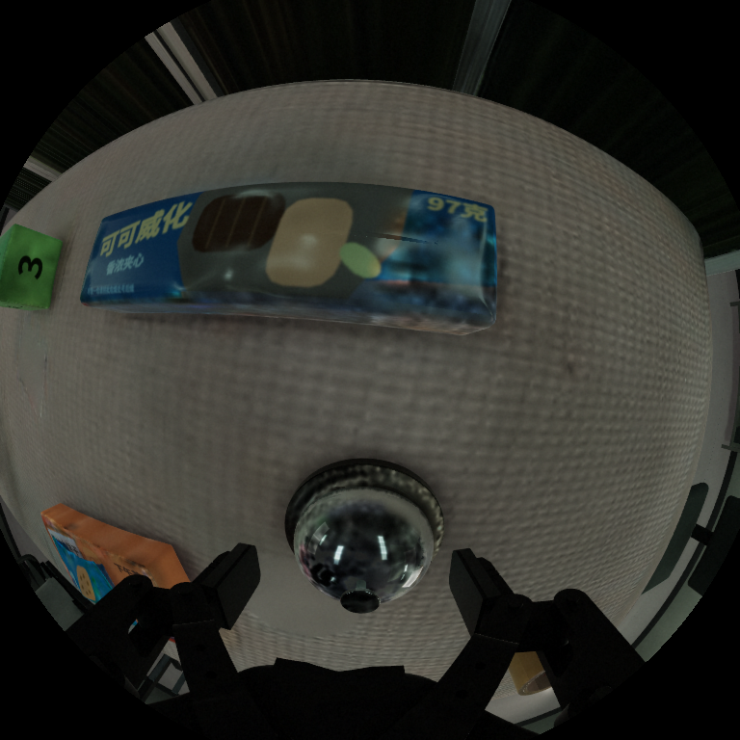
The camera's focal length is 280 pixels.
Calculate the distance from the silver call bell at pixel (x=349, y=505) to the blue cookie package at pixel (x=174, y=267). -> 12.3 cm.
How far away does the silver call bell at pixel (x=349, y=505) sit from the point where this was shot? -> 10.5 cm.
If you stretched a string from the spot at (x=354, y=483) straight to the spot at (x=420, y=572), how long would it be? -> 5.3 cm.
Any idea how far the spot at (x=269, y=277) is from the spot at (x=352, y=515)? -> 9.6 cm.
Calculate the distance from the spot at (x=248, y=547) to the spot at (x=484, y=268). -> 14.4 cm.
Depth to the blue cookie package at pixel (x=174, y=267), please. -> 9.0 cm.
